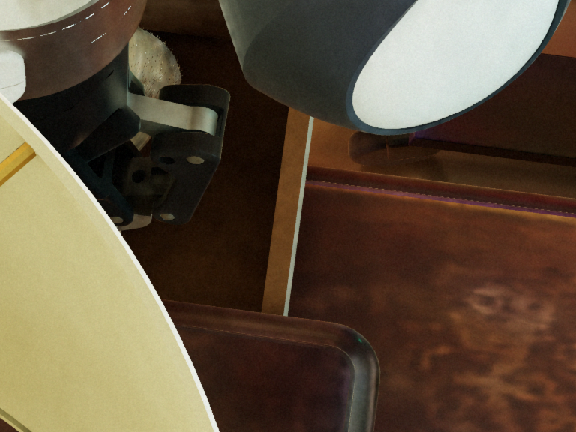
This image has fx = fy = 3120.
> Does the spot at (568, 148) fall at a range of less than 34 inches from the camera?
No
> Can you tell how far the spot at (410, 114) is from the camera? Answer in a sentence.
Looking through the camera, the spot at (410, 114) is about 33.8 inches away.
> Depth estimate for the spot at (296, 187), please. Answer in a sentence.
The spot at (296, 187) sits 44.7 inches from the camera.
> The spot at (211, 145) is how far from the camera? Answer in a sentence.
The depth of the spot at (211, 145) is 40.9 inches.
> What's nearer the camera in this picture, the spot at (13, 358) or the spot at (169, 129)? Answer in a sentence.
Looking at the spot at (13, 358) and the spot at (169, 129), what sits nearer the lens is the spot at (13, 358).
